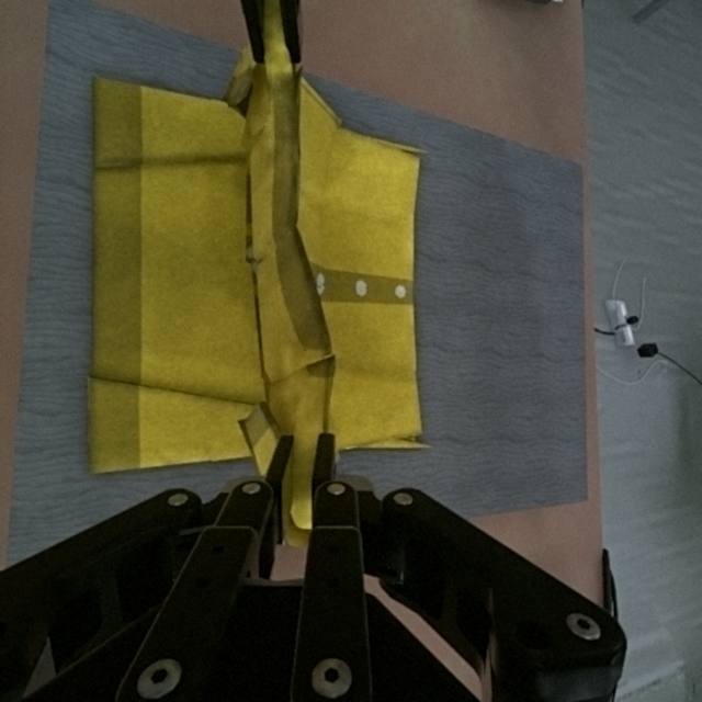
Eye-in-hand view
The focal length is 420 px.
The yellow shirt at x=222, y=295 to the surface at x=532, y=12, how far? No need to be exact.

About 61cm.

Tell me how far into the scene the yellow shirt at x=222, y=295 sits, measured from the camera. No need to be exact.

About 29cm.

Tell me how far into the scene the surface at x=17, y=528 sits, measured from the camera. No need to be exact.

About 24cm.

